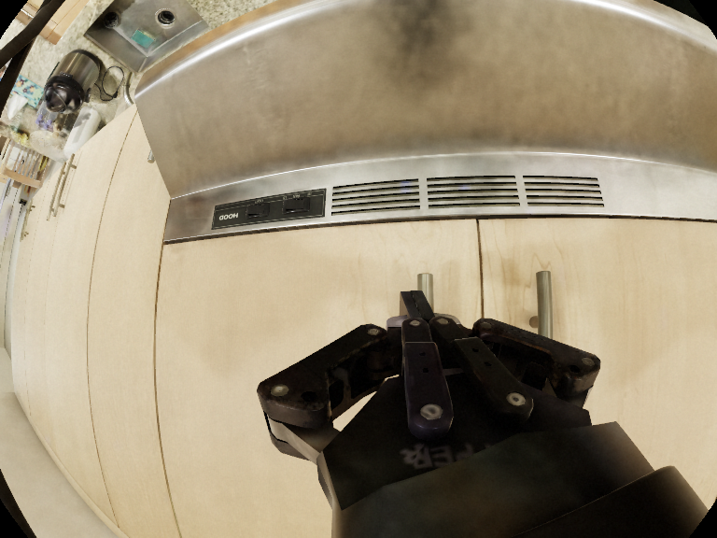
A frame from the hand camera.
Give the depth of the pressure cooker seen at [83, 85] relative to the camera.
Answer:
about 0.692 m
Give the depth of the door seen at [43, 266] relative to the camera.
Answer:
about 0.540 m
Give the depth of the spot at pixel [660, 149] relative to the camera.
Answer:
about 0.168 m
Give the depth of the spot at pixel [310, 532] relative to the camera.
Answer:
about 0.220 m
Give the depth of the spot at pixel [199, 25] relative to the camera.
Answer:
about 0.812 m
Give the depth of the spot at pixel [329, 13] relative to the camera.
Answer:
about 0.152 m
